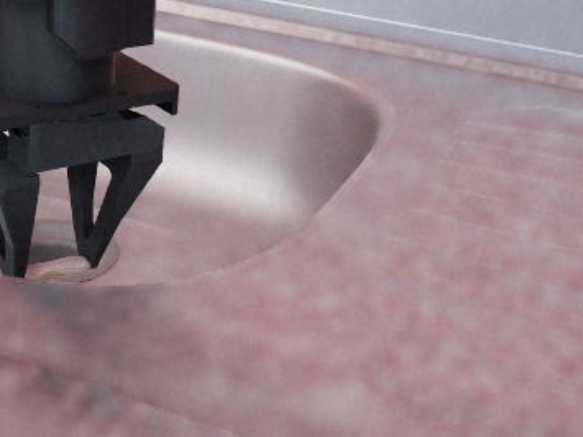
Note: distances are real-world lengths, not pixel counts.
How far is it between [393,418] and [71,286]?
12.9 cm

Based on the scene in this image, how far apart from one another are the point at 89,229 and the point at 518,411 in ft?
0.824

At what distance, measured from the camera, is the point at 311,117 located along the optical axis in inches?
25.03

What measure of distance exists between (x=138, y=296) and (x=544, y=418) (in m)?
0.146

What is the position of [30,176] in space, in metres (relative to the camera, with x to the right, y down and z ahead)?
(-0.112, -0.018, 0.408)

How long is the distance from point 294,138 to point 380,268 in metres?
0.267

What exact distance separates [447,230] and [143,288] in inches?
5.56

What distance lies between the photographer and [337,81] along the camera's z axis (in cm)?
61.6

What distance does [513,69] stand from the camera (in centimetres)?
64.2

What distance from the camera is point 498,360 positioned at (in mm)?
343

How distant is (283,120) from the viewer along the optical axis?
25.60 inches

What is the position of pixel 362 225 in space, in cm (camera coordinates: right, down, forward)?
(3.0, 0.3, 42.8)

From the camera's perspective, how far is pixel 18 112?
0.395 m

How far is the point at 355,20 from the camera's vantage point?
27.61 inches

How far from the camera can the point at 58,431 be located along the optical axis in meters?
0.268

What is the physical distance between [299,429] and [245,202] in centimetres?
37.8

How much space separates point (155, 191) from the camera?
68.3 cm

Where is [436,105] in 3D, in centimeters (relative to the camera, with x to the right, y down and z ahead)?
(8.3, -6.5, 58.0)
